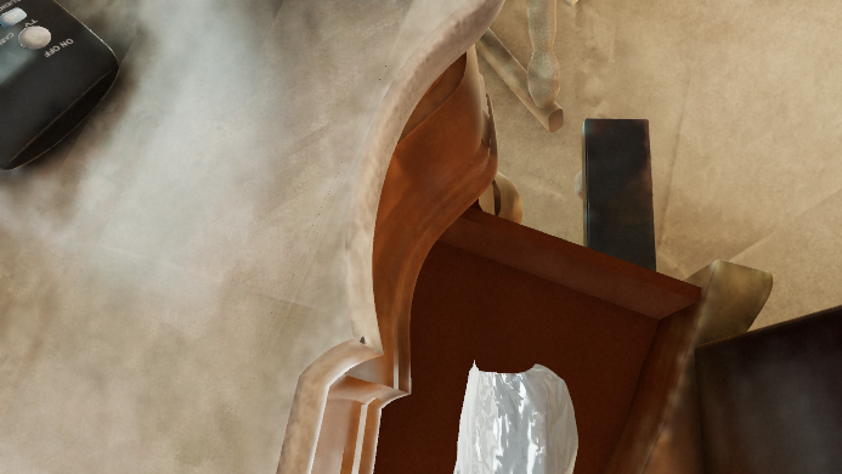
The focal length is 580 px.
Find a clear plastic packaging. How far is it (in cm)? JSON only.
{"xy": [533, 458], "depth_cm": 29.9}
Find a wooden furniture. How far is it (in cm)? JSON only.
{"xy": [536, 83], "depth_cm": 66.1}
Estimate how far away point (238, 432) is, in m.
0.156
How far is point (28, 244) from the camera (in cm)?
17.1
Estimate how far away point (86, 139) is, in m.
0.179
